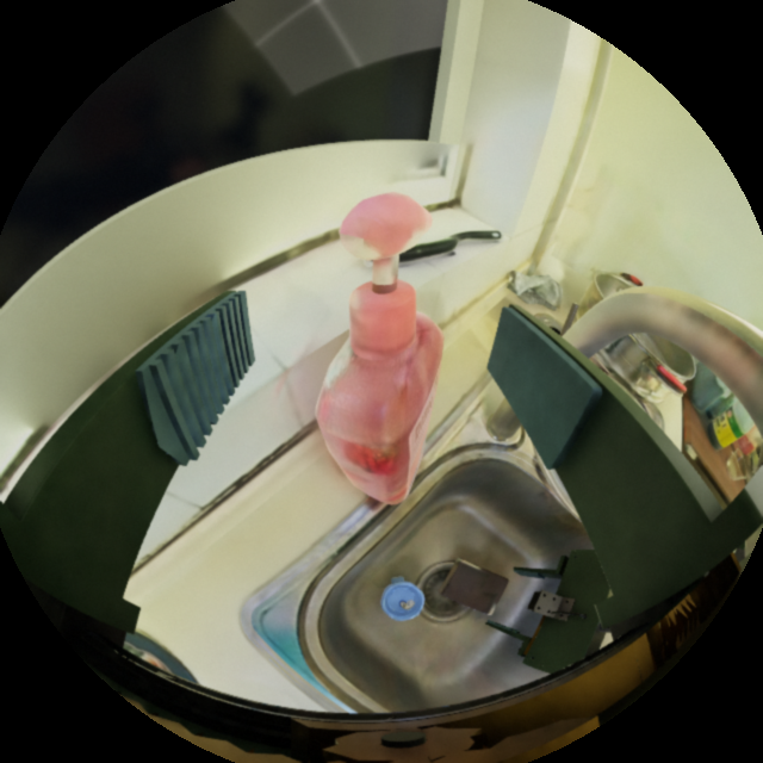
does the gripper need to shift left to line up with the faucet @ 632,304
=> No.
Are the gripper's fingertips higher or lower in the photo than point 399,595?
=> In the photo, the gripper's fingertips appear higher than point 399,595.
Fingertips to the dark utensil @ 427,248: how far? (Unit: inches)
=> Roughly 9.4 in.
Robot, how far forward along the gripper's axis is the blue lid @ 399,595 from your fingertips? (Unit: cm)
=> About 2.3 cm.
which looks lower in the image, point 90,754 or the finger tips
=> In the image, point 90,754 appears lower than the finger tips.
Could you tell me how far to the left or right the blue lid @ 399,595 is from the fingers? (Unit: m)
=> 0.031 m to the right to line up with the blue lid @ 399,595.
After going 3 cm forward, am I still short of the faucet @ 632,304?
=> Yes.
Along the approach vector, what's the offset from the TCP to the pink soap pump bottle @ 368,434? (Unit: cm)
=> 3.0 cm along the approach axis.
